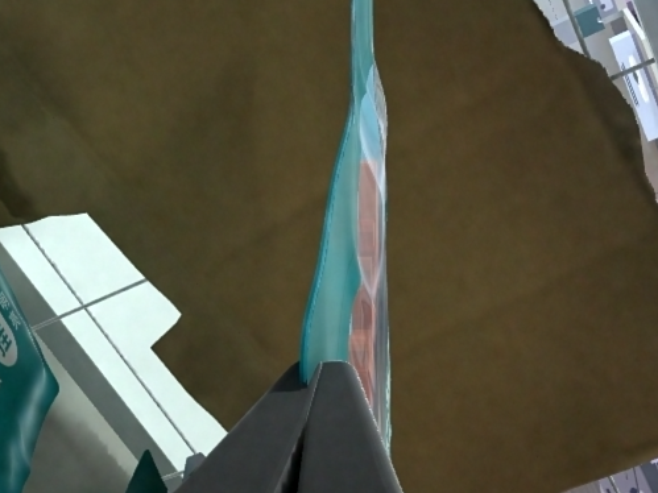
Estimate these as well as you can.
Can you estimate how far the teal packet located at (360,282) is from pixel (595,119), in inches? Leave out the unit. 8.1
I need to know which of pixel (468,436) and the teal packet located at (360,282) is farther from the camera. pixel (468,436)
Is pixel (595,119) farther from the camera than pixel (307,264)? No
Find the real distance, not the image one, between pixel (280,186) and pixel (307,264). [inches] Leave out the unit. 1.5
Checking: how far is pixel (280,186) from my camera right now, in inches? Leave out the unit. 14.1
I want to know how far pixel (578,291) is from the camera. [inches] Leave out the unit. 13.7
